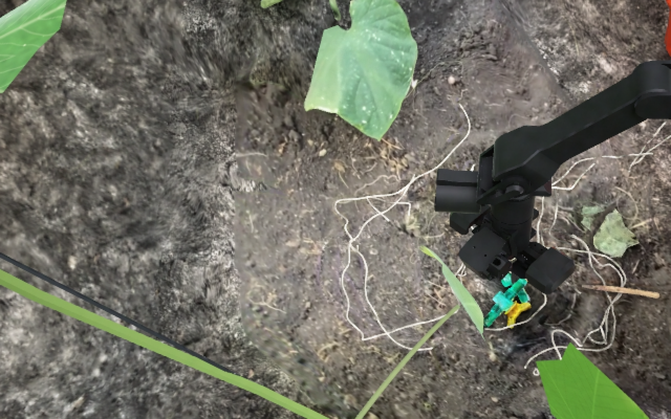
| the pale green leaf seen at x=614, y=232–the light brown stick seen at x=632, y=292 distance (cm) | 12 |
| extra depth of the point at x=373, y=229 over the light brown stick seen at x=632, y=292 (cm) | 17 |
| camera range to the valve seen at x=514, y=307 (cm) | 106 |
